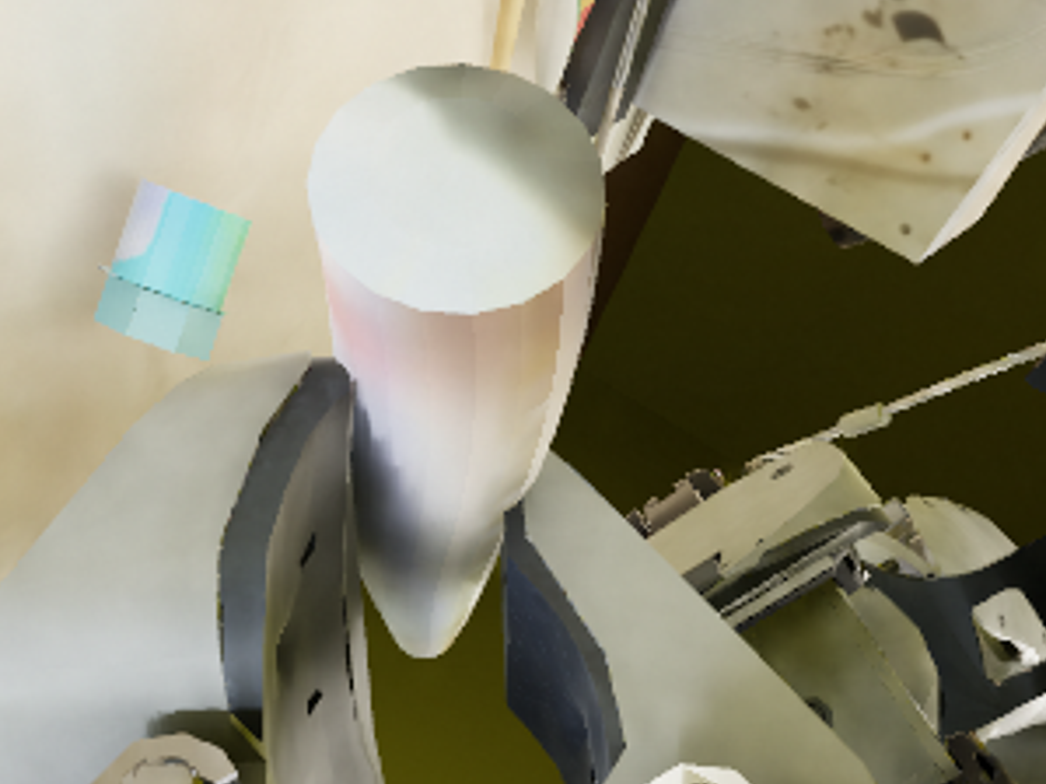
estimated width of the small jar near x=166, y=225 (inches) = 1
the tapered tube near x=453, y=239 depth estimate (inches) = 3
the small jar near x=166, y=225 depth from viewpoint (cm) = 29
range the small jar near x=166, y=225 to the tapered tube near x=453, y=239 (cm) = 22
